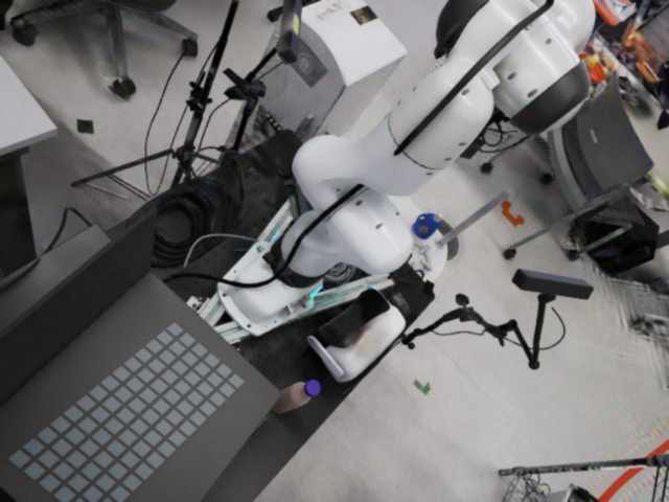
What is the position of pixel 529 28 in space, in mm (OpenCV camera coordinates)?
(228, -260, 601)

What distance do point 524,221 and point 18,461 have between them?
249.4cm

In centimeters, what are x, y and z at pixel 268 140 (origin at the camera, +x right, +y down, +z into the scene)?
(-17.1, -28.5, 132.3)

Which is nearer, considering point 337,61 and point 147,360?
point 147,360

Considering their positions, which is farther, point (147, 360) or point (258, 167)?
point (258, 167)

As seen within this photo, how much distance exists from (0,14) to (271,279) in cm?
160.3

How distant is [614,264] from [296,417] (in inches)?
92.60

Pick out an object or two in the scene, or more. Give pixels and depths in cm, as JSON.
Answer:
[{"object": "drinking bottle", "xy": [310, 387], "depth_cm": 90.7}, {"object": "grey chair", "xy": [112, 16], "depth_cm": 194.2}]

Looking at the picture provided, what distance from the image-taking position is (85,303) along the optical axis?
2.511 ft

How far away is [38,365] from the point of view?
0.79 meters

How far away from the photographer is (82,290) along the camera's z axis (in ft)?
2.34

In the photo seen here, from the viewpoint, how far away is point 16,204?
117.9 centimetres

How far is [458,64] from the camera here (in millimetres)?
625

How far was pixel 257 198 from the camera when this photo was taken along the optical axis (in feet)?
4.07

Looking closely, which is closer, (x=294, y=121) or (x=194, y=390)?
(x=194, y=390)

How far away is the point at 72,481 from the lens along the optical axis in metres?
0.77

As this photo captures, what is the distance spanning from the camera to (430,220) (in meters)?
1.67

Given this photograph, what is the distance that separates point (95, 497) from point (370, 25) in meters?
1.33
